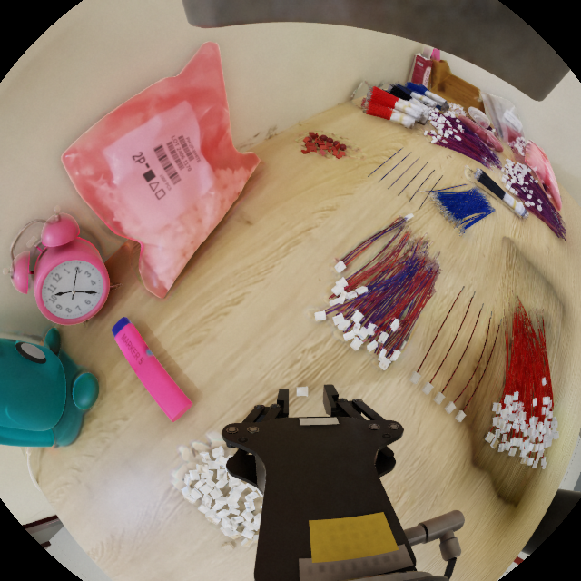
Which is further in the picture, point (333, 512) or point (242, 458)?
point (242, 458)

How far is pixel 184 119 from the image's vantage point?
0.168 metres

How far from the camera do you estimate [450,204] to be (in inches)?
10.99

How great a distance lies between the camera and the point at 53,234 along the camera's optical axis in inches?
5.29

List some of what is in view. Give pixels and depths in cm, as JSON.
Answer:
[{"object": "pink alarm clock", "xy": [65, 260], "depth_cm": 15.1}]

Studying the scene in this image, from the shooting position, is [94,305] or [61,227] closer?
[61,227]

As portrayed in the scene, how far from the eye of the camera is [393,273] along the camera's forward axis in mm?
234

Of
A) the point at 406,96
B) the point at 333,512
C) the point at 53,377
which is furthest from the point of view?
the point at 406,96

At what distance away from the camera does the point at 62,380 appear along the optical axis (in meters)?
0.174

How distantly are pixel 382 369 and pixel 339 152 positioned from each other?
291 millimetres

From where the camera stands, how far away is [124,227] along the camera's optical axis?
0.611ft

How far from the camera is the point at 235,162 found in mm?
241

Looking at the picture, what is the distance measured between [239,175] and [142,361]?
0.215 metres

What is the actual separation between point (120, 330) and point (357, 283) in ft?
0.773

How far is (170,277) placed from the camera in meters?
0.215

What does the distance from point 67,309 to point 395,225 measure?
0.366 meters

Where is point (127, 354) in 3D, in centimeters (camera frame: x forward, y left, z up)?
(18.7, 15.0, -5.9)

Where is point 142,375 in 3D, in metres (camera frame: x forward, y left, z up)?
(0.180, 0.131, -0.075)
